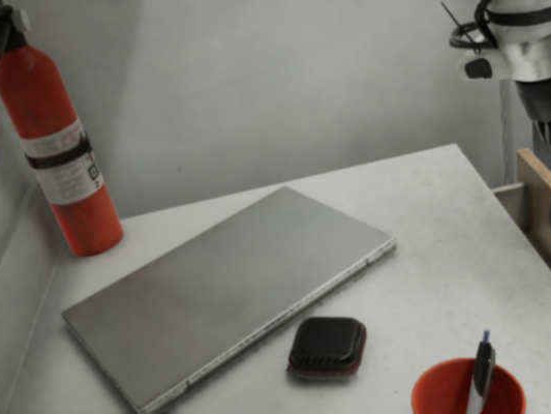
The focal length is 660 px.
A straight line from the pen at (475, 402) to point (190, 26) would be 67.5 centimeters long.
The straight-line distance between the silver laptop at (287, 232) and the red fire extinguisher at (26, 65) is 38.9 centimeters.
Of the red fire extinguisher at (26, 65) and the pen at (475, 402), the more remote from the camera is the red fire extinguisher.
The distance from the camera to the silver laptop at (287, 232) is 86.3 centimeters.
Point (241, 348) appears at a camera distance of 70.3 centimeters.
The z-distance from the camera to point (190, 26) is 95.8 centimeters.
Seen from the camera, point (550, 33) lies at a depth of 59.2 centimeters.
